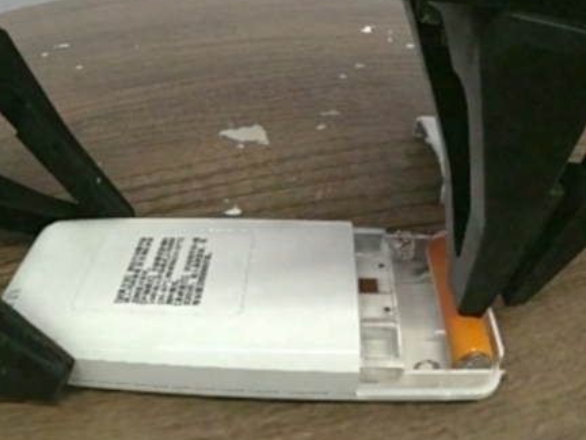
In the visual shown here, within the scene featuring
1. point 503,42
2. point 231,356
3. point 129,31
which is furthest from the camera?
point 129,31

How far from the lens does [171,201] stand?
185mm

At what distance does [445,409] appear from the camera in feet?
0.377

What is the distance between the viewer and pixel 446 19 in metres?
0.074

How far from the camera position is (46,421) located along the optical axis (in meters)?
0.110

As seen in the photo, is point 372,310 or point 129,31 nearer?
point 372,310

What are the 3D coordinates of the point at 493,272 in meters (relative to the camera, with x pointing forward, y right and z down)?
(0.101, 0.041, 0.010)

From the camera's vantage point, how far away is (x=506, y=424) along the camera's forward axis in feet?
0.363

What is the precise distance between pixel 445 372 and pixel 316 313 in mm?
32

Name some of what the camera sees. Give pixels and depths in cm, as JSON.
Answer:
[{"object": "orange battery", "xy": [457, 332], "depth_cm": 11.6}, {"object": "white remote control", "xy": [124, 296], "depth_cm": 11.8}]

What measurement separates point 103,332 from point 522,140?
0.307 ft

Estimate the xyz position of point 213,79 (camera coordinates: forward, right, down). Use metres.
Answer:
(0.284, -0.044, -0.080)

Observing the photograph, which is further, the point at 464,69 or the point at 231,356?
the point at 231,356

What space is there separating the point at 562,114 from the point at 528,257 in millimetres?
49

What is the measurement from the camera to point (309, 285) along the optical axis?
0.397 ft

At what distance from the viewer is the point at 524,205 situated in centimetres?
8.4

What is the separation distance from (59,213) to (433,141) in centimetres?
13.7

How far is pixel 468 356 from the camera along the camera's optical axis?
0.110 metres
